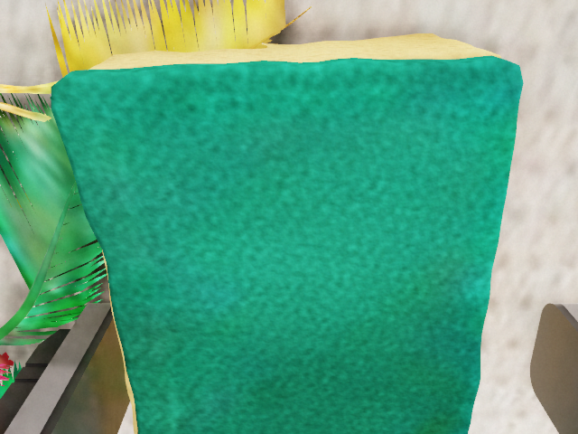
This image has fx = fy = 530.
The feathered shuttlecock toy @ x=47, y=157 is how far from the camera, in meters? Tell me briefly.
Somewhere near 0.097 m.
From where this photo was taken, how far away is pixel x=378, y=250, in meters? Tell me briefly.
Around 0.083 m.
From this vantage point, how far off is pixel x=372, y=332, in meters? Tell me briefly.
Roughly 0.089 m from the viewpoint.
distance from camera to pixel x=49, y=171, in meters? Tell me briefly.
Approximately 0.098 m.
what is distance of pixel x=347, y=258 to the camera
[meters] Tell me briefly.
Around 0.083 m.
